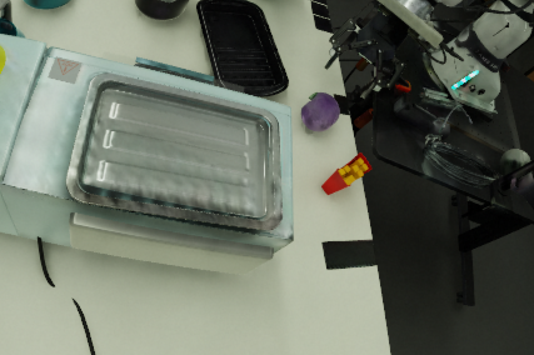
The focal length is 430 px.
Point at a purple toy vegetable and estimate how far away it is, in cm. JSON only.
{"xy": [327, 110], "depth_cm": 79.0}
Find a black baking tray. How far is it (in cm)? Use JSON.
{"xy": [229, 19], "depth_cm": 86.4}
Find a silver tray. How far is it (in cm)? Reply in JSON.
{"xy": [149, 140], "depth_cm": 44.4}
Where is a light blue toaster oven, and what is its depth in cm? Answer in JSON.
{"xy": [6, 140], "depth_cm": 35.6}
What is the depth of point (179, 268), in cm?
59.7
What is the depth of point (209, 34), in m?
0.779
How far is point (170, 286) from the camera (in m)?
0.579
